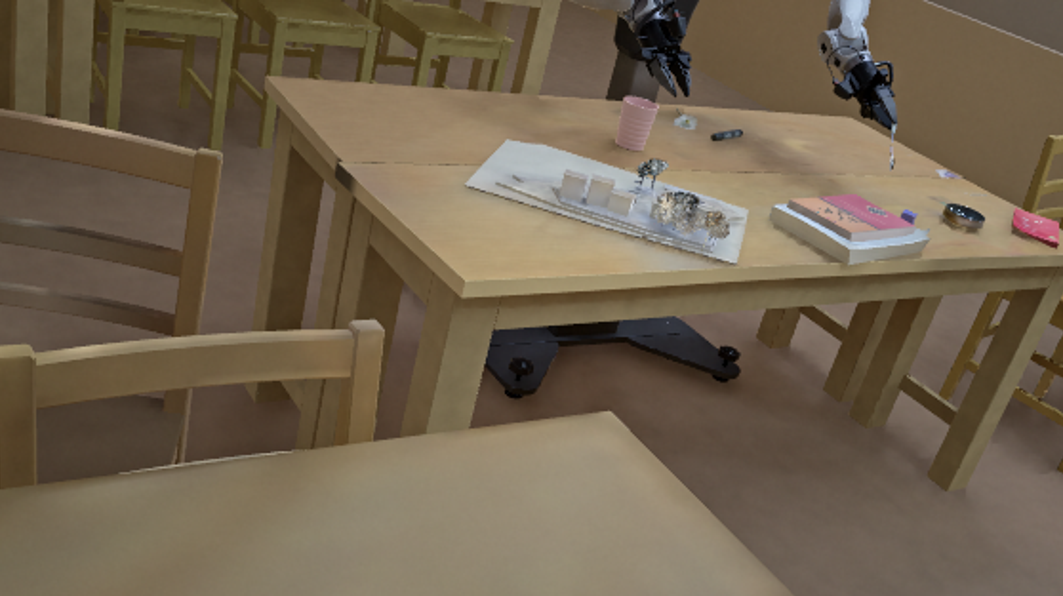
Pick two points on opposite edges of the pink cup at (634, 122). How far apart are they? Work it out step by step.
Physical size ≈ 12.6 cm
Edge pixels: (625, 150), (642, 99)
Size in the image = √((642 - 625)² + (150 - 99)²) = 54 px
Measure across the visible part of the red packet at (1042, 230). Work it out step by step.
Physical size ≈ 12.2 cm
Edge pixels: (1011, 220), (1059, 236)
Size in the image = √((1059 - 1011)² + (236 - 220)²) = 51 px
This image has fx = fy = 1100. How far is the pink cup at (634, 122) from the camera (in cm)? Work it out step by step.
Depth = focal length × physical size / size in the image = 1100 × 12.6 / 54 = 256.7 cm
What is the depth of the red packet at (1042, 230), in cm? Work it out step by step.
Depth = focal length × physical size / size in the image = 1100 × 12.2 / 51 = 263.1 cm
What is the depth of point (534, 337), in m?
3.060
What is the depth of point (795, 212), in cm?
222.0
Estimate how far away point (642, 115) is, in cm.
238.7
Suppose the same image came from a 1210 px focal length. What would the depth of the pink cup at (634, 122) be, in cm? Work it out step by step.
Depth = focal length × physical size / size in the image = 1210 × 12.6 / 54 = 282.3 cm
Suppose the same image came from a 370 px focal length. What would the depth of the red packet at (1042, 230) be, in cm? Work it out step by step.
Depth = focal length × physical size / size in the image = 370 × 12.2 / 51 = 88.5 cm
